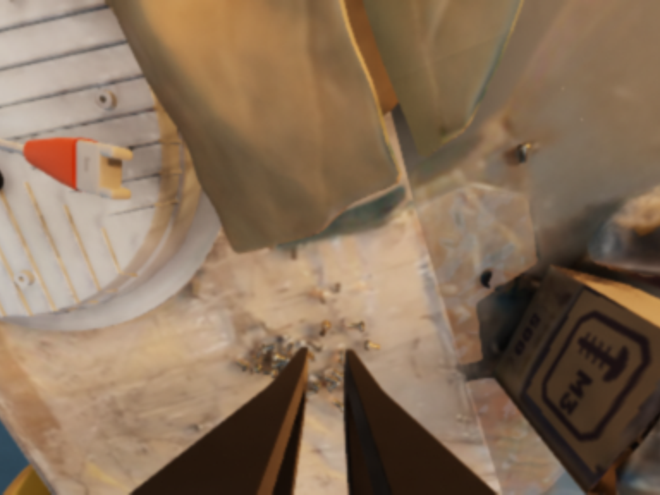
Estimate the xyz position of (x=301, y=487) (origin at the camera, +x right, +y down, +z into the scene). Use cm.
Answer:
(-1.7, 14.6, 16.8)

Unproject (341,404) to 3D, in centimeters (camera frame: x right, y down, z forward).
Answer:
(0.6, 8.4, 14.8)

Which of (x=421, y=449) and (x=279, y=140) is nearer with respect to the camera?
(x=421, y=449)

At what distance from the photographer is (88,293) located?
0.361ft

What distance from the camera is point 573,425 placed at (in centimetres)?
10.5

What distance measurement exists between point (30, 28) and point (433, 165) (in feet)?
0.50

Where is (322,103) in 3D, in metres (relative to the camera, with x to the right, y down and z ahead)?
(-0.002, -0.035, 0.067)

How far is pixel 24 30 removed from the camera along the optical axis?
88 millimetres

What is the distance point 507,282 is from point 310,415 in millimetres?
126

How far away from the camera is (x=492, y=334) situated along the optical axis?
0.15 metres

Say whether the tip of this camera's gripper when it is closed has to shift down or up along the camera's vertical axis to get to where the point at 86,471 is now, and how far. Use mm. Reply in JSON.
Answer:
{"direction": "down", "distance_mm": 88}

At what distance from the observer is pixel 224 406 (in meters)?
0.15

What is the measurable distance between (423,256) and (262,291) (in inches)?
3.20

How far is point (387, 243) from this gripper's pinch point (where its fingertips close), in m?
0.06

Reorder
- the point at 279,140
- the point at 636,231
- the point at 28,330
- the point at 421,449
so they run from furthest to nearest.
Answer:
the point at 28,330 > the point at 636,231 > the point at 279,140 > the point at 421,449

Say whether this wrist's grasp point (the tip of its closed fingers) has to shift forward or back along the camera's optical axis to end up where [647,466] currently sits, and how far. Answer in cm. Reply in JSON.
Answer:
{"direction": "back", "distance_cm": 2.5}

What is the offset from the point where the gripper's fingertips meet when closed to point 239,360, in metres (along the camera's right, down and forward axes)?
(-0.045, 0.013, 0.032)

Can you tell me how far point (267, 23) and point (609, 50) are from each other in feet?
0.47

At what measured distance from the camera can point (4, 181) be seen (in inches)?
3.91

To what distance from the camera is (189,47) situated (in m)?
0.07

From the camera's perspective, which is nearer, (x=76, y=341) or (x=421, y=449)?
(x=421, y=449)

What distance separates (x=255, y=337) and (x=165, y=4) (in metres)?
0.13

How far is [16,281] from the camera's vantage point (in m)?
0.11

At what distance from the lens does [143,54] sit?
0.07m

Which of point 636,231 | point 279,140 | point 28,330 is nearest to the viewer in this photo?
point 279,140

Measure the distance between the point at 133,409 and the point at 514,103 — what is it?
0.806ft
